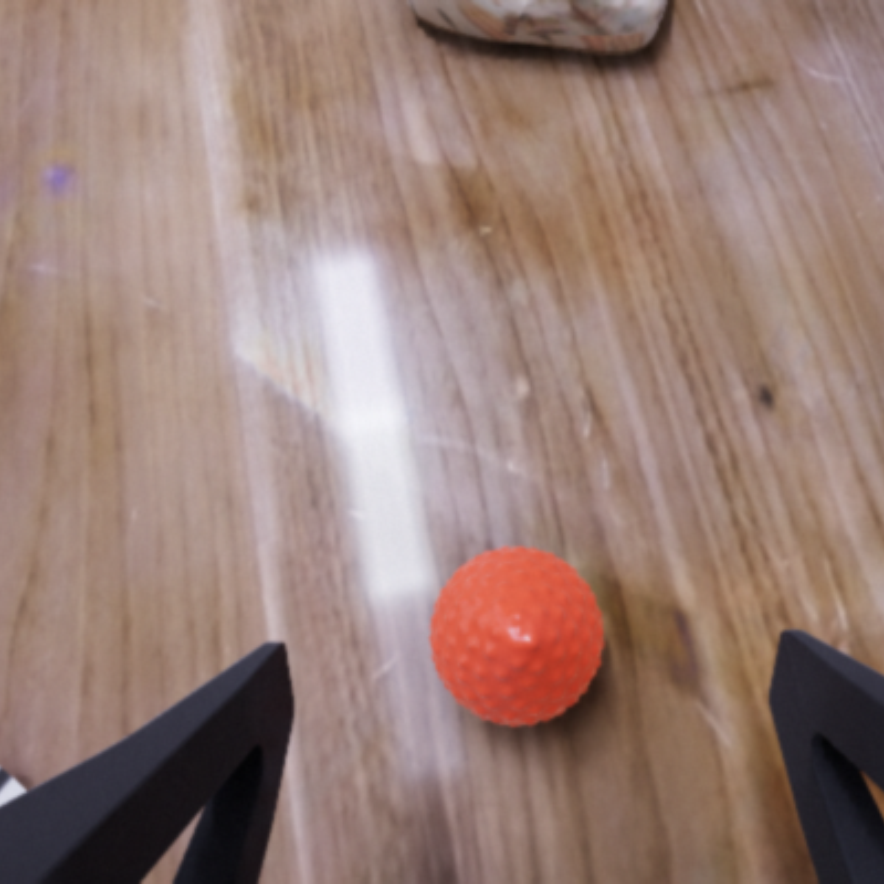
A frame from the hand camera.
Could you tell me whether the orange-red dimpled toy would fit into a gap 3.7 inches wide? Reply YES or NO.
YES
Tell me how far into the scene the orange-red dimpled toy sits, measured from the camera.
5.7 inches
